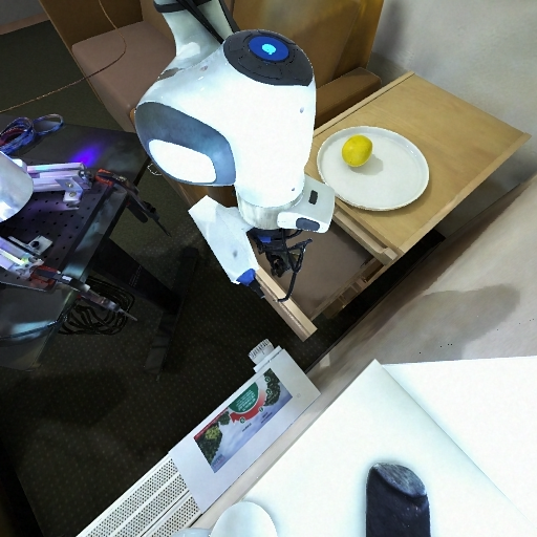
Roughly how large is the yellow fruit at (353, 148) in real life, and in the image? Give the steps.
Physical size ~ 6.8 cm
Edge pixels: (344, 144), (370, 157)
Apparent size = sqrt((370 - 344)**2 + (157 - 144)**2) = 29 px
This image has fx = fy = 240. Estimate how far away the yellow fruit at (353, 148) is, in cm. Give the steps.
Distance from the camera = focal length * physical size / apparent size = 240 * 6.8 / 29 = 56.3 cm
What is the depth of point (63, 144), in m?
0.63
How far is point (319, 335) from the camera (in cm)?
113.1
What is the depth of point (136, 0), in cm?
142.4
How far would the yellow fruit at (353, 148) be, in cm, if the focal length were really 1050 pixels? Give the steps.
Distance from the camera = focal length * physical size / apparent size = 1050 * 6.8 / 29 = 246.2 cm
